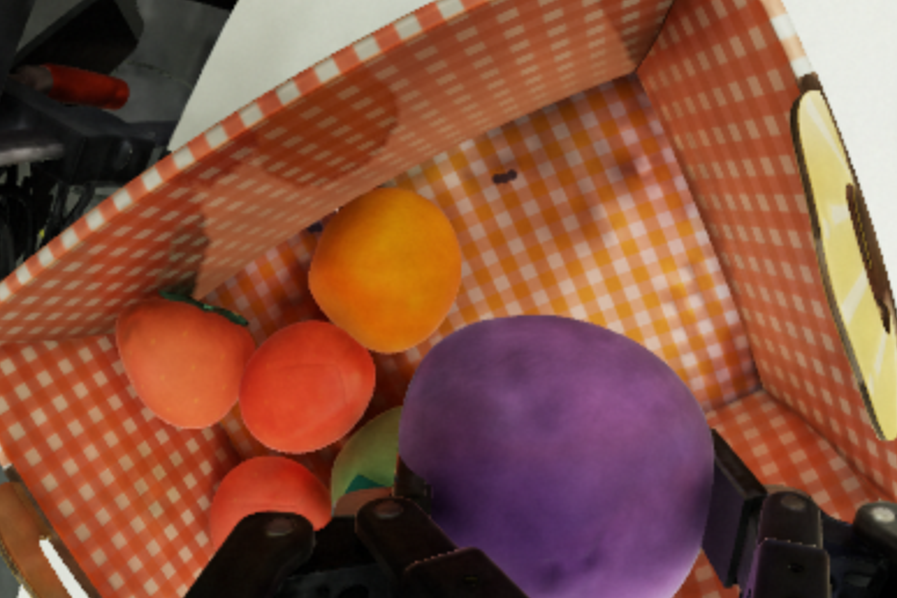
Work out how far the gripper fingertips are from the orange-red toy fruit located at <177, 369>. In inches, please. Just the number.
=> 5.2
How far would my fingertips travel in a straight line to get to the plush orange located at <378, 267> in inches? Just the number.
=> 3.1
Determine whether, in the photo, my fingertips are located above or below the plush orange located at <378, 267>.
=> below
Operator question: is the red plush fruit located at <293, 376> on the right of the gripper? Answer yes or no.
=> no
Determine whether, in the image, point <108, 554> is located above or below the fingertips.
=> below
